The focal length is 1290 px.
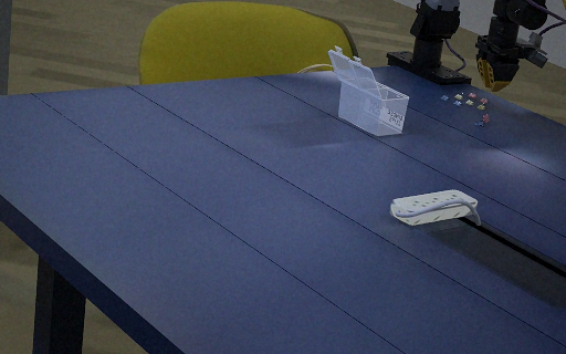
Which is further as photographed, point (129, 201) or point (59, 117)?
point (59, 117)

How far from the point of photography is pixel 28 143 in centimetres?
211.9

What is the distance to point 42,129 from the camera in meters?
2.189

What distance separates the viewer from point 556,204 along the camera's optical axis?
2.159 metres

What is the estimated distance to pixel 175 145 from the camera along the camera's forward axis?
7.212ft

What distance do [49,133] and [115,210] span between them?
0.341 m

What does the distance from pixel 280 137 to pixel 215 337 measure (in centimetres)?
79.5

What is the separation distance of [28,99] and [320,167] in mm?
559

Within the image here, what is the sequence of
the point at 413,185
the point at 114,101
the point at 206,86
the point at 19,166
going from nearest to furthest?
the point at 19,166 < the point at 413,185 < the point at 114,101 < the point at 206,86

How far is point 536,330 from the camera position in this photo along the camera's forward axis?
1692 millimetres

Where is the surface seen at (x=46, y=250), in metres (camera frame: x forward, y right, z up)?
(1.791, -0.327, -0.102)

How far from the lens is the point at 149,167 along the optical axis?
6.832 feet

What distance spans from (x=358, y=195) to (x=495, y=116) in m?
0.621

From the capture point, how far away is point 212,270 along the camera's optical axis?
68.59 inches

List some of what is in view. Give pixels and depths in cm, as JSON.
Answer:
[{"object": "white power strip cord", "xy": [420, 212], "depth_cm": 194.5}]

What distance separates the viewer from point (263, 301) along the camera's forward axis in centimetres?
167.2

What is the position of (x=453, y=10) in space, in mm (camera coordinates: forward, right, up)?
(2762, 365, 355)

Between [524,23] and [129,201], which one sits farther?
[524,23]
